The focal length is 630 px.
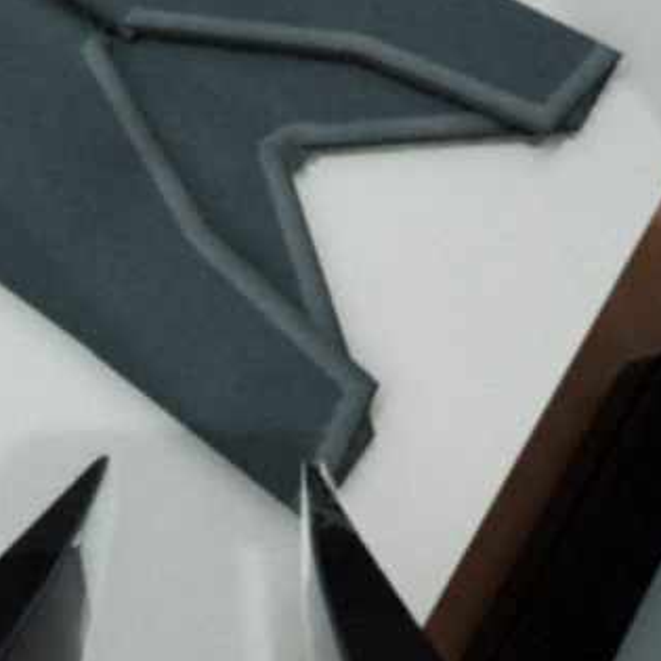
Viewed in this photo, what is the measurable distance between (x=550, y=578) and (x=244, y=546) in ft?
2.206

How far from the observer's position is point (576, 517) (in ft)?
2.614

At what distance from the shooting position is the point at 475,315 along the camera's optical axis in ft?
0.634

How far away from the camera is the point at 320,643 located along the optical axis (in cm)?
9.0

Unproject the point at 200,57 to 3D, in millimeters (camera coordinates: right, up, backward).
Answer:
(-44, 92, -195)

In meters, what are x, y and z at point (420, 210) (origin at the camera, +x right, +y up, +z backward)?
(0.027, 0.040, -0.197)

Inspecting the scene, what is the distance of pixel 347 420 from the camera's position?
178mm

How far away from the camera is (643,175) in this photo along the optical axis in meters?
0.203

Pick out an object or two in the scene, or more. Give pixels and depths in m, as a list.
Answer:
- dark grey garment (168,101): 0.192 m

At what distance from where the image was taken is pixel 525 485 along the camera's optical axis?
0.936 meters

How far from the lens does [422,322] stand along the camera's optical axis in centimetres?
19.2

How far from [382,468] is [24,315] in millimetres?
114

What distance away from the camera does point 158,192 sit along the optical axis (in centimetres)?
18.3
